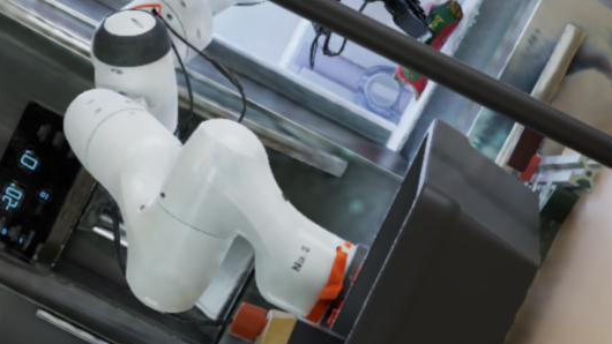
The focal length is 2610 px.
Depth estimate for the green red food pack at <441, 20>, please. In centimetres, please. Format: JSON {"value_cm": 389}
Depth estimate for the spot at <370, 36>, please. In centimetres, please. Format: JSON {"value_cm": 289}
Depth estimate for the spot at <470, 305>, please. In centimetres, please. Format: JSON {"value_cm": 278}
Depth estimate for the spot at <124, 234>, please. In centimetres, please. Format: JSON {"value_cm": 389}
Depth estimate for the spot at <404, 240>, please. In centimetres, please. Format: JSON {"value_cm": 276}
